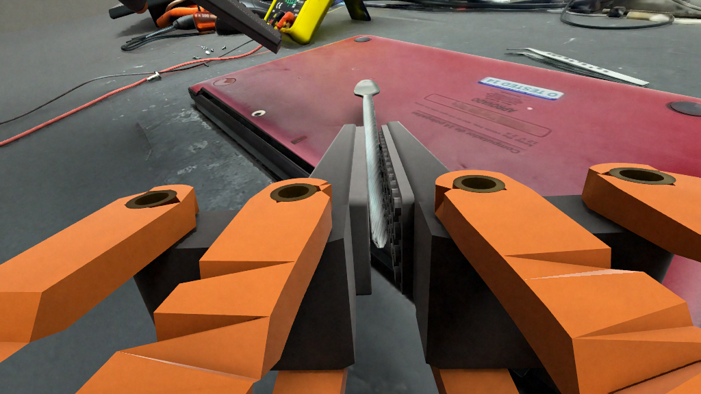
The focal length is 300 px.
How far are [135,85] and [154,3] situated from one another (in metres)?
0.327

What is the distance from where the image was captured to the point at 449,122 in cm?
17.9

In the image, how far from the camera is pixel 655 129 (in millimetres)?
157

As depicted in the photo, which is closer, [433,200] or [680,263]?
[433,200]

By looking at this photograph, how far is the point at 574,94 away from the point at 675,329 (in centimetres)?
22.8

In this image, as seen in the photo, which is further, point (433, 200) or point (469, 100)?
point (469, 100)

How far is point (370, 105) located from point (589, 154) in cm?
10.7

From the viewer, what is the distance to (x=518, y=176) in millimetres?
137

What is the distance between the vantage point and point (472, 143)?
160mm

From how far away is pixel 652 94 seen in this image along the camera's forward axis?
0.187 m

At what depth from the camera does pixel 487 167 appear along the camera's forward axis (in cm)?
14.3

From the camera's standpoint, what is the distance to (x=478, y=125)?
17.4cm

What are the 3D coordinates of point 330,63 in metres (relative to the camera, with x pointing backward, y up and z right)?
(-0.282, 0.124, -0.018)

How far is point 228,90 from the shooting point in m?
0.250

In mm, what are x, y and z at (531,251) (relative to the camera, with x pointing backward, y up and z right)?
(-24, -4, 14)

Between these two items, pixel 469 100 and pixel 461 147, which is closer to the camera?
pixel 461 147

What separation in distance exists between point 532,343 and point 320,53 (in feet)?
1.098
